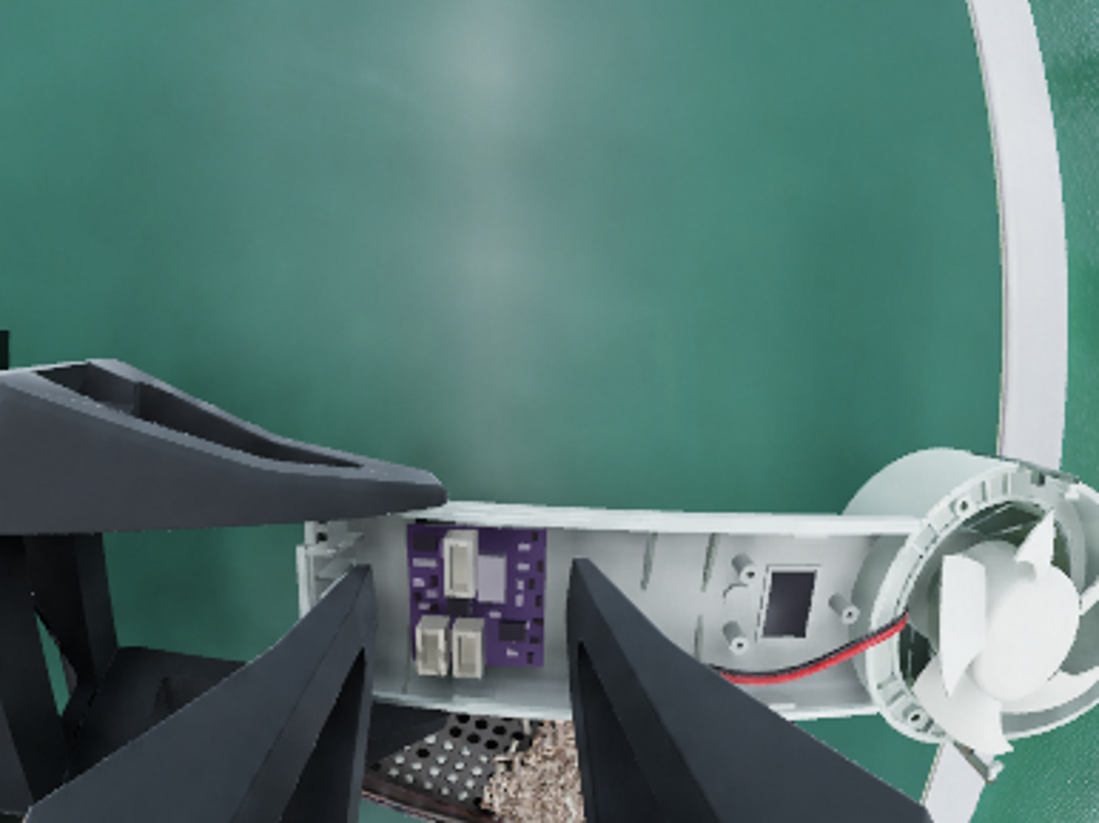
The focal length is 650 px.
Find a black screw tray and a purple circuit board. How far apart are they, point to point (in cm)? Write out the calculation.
Black screw tray: at (374, 787), depth ≈ 17.5 cm
Purple circuit board: at (502, 625), depth ≈ 11.7 cm
Difference across the image ≈ 8.8 cm
Depth difference = 17.5 − 11.7 = 5.8 cm
Total distance = √(difference across the image² + depth difference²) = √(8.8² + 5.8²) = 10.5 cm
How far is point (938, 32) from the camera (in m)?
0.182
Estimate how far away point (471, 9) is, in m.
0.174
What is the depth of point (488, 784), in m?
0.182
